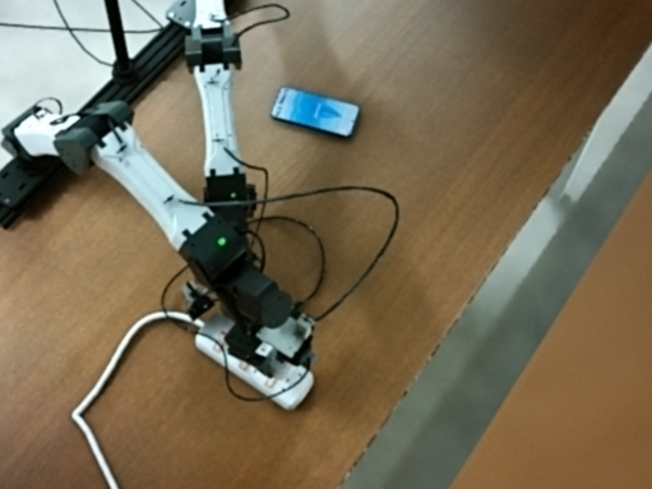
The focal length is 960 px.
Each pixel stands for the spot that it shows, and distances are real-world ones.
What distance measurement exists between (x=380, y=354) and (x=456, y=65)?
0.64m

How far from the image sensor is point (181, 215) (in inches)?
51.98

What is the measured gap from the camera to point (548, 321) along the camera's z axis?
247.9cm

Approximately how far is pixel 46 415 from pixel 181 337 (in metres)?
0.25

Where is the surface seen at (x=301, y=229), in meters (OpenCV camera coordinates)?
(-0.043, -0.027, 1.717)

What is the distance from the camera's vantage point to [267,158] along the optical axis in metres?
1.79

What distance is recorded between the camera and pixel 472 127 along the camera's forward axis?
1.84 meters

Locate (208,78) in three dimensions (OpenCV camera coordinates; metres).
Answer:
(-0.191, -0.270, 1.574)

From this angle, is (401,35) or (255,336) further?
(401,35)

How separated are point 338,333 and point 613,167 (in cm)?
140.2

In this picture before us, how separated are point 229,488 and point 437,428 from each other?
944mm

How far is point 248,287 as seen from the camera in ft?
4.32

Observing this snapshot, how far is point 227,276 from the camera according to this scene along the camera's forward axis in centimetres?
135.0

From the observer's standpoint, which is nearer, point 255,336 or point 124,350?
point 255,336

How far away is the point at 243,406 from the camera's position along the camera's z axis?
5.087ft

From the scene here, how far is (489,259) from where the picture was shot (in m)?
1.70

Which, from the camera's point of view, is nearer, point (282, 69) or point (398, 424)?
point (282, 69)
